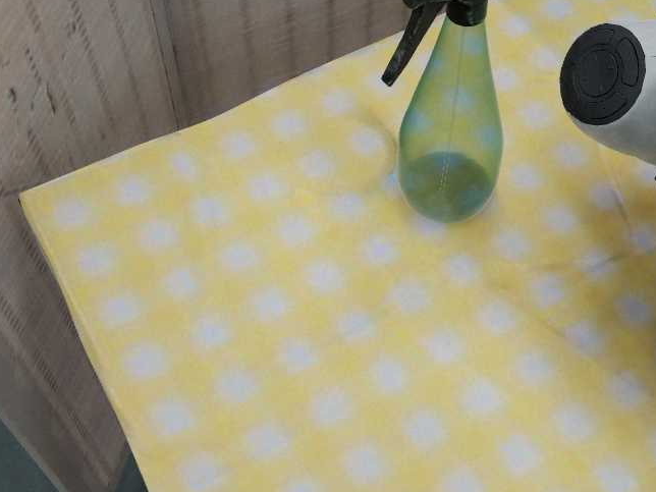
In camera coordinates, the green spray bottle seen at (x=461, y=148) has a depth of 32.7 in.
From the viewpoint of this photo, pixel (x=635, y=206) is 36.7 in away.
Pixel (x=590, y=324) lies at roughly 34.1 in from the camera.
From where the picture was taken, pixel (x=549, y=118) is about 39.0 in away.
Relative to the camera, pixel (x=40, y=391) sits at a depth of 47.0 in.
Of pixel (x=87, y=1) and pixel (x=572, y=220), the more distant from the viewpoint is pixel (x=87, y=1).
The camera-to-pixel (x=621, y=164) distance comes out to 37.8 in.
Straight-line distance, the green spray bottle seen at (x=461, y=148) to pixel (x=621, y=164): 8.5 in.
